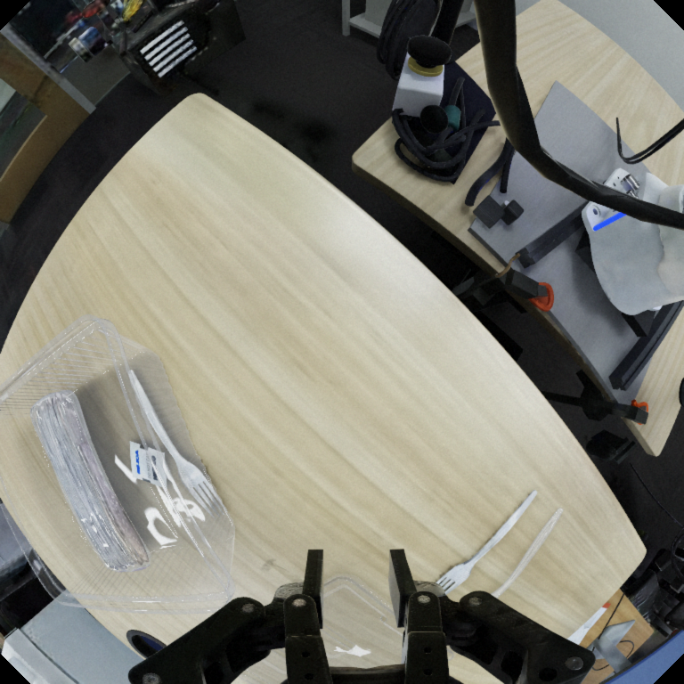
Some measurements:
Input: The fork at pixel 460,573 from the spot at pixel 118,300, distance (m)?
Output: 0.44
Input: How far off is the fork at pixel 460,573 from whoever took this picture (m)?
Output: 0.25
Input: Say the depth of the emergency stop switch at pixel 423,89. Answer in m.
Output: 0.28
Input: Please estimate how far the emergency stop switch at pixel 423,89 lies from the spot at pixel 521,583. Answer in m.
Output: 0.58
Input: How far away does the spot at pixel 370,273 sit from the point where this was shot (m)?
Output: 0.26
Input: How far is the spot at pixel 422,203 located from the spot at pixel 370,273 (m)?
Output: 0.16
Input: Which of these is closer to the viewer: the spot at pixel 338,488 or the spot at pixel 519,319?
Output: spot at pixel 338,488
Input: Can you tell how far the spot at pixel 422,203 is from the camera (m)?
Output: 0.36
